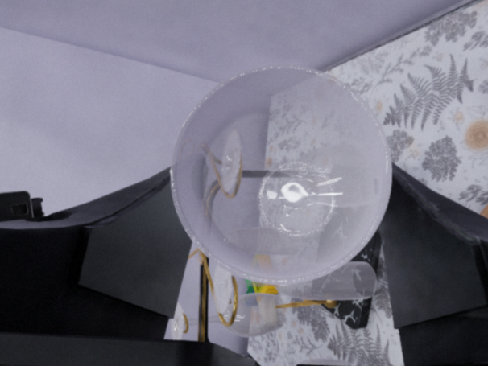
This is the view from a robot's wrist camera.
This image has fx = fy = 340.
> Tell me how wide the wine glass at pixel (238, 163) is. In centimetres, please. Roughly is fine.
About 6 cm across.
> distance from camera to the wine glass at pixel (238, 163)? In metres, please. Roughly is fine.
It's about 0.18 m away.
